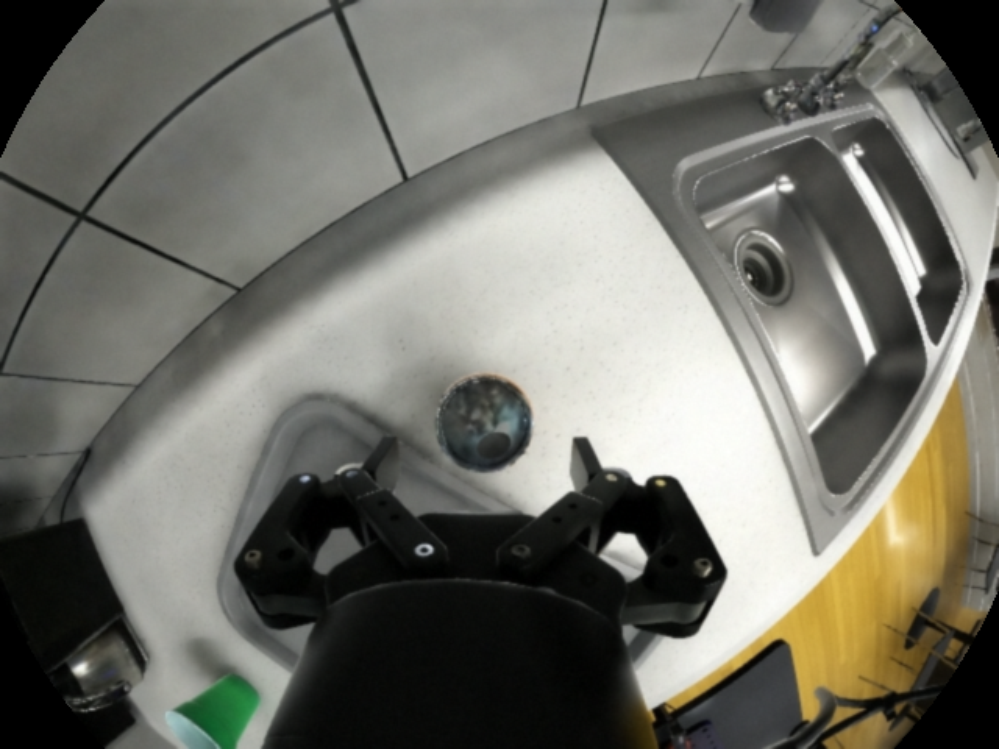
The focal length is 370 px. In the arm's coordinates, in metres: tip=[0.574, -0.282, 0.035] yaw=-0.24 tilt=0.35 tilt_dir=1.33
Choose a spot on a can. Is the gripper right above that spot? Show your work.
Can: pixel (503, 418)
Spot straight below the gripper: (486, 441)
Gap right in the image ≈ 0.009 m
Gap up in the image ≈ 0.013 m
Image right, in the arm's axes = (cos(yaw), sin(yaw)) = (cos(-0.24), sin(-0.24)) = (0.971, -0.238)
Image up, in the arm's axes = (-sin(yaw), cos(yaw)) = (0.238, 0.971)
Move = gap right × image right + gap up × image up = 0.009 × (0.971, -0.238) + 0.013 × (0.238, 0.971) = (0.012, 0.010) m
Goal = tip + move = (0.574, -0.282) + (0.012, 0.010) = (0.586, -0.272) m
Length of the move = √(0.012² + 0.010²) = 0.016 m
Lined up (within 0.02 m)? 0.016 < 0.02, so yes
